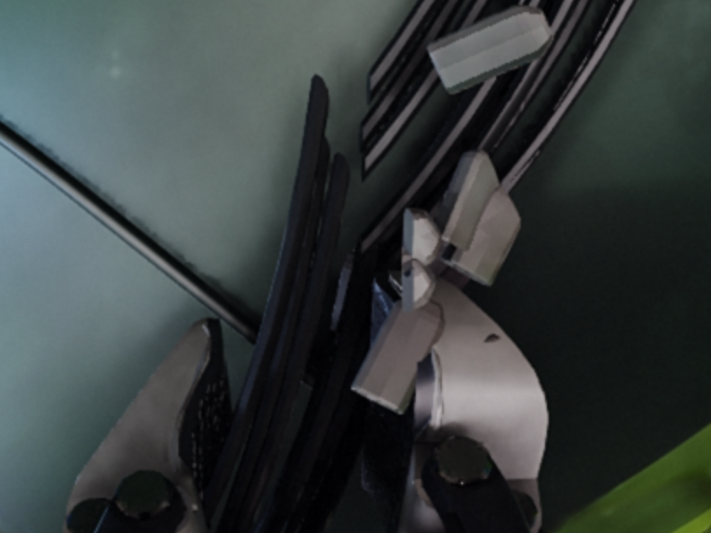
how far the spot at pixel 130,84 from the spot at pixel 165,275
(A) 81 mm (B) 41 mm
B
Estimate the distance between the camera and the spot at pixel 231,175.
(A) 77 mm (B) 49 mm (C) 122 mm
C
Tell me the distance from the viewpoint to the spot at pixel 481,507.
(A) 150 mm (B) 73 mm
B
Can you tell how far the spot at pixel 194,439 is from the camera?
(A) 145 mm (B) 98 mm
B
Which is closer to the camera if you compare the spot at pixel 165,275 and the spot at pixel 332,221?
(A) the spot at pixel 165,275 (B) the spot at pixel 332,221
B
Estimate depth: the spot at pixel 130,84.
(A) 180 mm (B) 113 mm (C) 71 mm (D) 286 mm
B
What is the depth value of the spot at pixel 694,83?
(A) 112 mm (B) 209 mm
A
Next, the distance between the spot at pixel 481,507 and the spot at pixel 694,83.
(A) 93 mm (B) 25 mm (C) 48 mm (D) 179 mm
A
